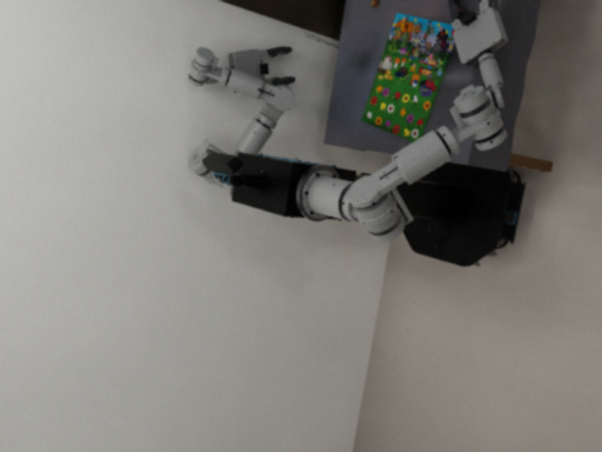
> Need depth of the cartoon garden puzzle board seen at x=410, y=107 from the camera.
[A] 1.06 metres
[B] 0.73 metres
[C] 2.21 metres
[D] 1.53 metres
C
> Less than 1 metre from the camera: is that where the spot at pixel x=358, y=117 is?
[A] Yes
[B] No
B
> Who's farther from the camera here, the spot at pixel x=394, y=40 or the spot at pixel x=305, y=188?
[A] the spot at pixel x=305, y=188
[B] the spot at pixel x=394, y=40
B
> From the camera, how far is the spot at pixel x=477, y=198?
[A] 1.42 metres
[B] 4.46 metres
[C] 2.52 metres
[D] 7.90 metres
C
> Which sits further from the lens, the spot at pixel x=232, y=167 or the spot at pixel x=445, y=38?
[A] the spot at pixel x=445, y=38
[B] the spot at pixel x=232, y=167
A
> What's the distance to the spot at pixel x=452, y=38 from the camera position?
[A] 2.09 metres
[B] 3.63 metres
A
